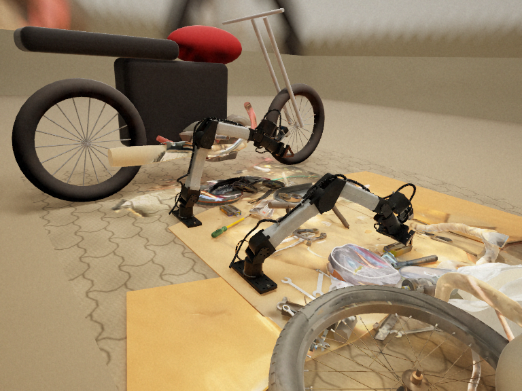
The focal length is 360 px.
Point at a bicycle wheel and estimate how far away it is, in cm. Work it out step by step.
Location: (339, 304)
Edges: (277, 338), (505, 338)
Size in the image = 505 - 277 = 228 px
Physical size ≈ 55.1 cm
Depth = focal length · physical size / size in the image = 360 · 55.1 / 228 = 87.0 cm
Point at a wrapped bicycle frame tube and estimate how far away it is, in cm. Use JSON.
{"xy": [493, 235], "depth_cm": 135.1}
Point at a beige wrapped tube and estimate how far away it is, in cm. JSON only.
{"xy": [465, 284], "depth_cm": 96.3}
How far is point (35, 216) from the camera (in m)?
1.623
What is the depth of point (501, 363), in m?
0.710
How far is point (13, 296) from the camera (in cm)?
107.9
